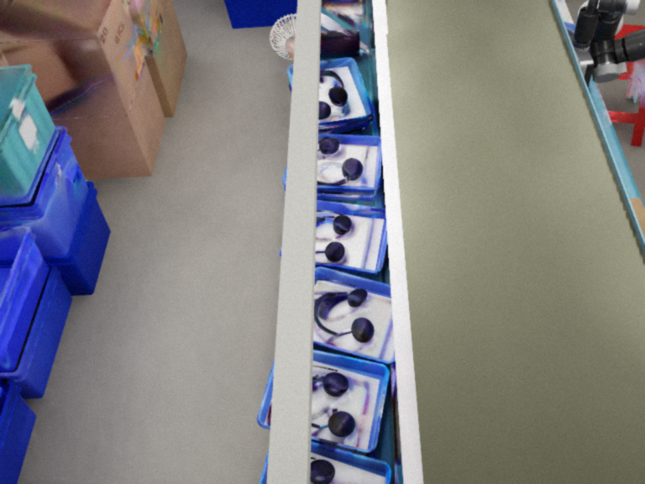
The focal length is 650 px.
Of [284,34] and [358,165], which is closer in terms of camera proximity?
[358,165]

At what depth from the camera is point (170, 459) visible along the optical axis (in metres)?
2.394

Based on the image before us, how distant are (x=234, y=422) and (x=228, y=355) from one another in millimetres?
292

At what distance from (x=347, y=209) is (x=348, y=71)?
597mm

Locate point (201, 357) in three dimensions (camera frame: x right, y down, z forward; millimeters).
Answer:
(-493, 473, 2647)

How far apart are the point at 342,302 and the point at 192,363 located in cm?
103.5

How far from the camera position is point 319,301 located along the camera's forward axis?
5.974 ft

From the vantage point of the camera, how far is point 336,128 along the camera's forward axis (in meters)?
2.195

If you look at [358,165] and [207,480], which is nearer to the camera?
[358,165]

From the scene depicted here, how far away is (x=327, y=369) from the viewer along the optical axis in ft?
5.631

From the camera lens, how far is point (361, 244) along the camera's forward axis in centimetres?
196.6

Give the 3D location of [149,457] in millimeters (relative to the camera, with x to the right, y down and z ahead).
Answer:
(-641, 801, 2404)

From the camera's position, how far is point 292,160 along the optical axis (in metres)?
1.130

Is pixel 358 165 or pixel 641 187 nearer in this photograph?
pixel 358 165

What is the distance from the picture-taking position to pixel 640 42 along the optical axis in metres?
1.802

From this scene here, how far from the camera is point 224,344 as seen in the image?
2.675m

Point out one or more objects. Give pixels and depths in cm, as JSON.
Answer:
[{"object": "black headset", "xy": [344, 419], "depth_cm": 158.2}, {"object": "blue tray", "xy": [381, 374], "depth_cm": 169.3}]

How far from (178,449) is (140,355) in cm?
45.7
